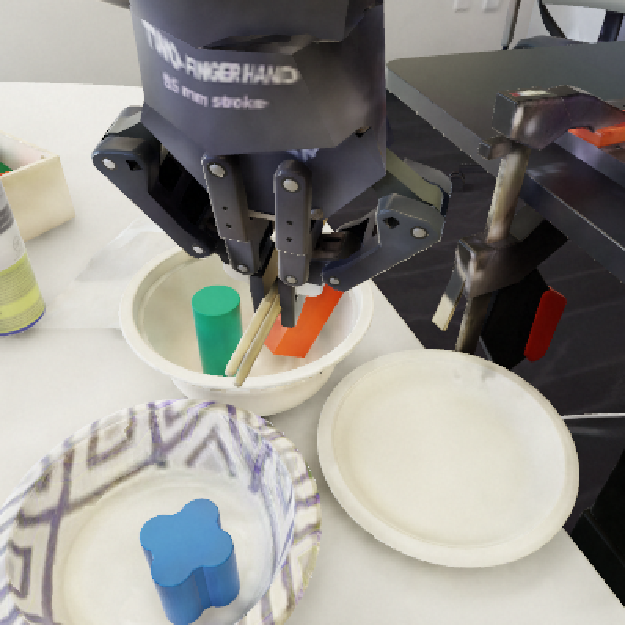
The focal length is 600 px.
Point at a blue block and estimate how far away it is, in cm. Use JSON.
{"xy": [176, 564], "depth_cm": 25.7}
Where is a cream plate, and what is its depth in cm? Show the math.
Location: (492, 462)
Endpoints: (320, 415), (576, 500)
Span in the image = √((576 − 320)² + (500 − 415)²) = 270 px
Physical span ≈ 14.9 cm
Depth = focal length × physical span / span in the image = 600 × 14.9 / 270 = 33.1 cm
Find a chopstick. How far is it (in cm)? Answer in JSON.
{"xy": [274, 316], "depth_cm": 26.3}
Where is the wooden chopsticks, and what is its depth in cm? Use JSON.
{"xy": [255, 322], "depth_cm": 25.2}
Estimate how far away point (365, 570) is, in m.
0.30
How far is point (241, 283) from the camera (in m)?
0.44
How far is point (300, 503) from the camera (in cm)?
28.5
